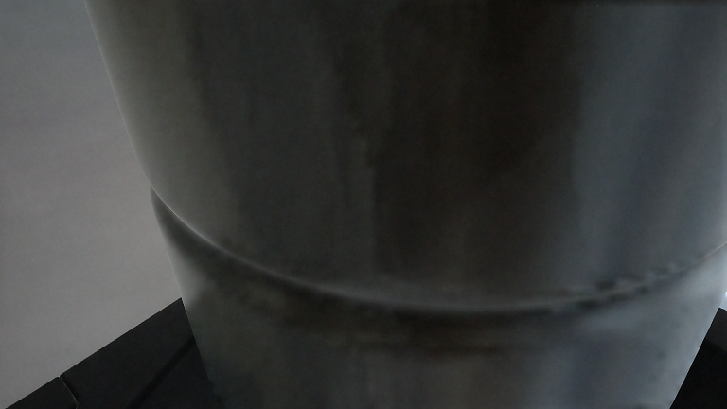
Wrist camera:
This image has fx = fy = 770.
Q1. Given 2.6 cm, is the spot at column 192, row 116 nearer the camera than that?
A1. nope

Q2. What distance separates the spot at column 149, row 257 from the camera?
A2. 23.1 cm

Q3. Looking at this photo, is the spot at column 47, row 80 farther from the camera than the spot at column 706, row 150?
A3. yep

Q4. From the camera, how far is the spot at column 712, row 13?
A4. 4.0 cm

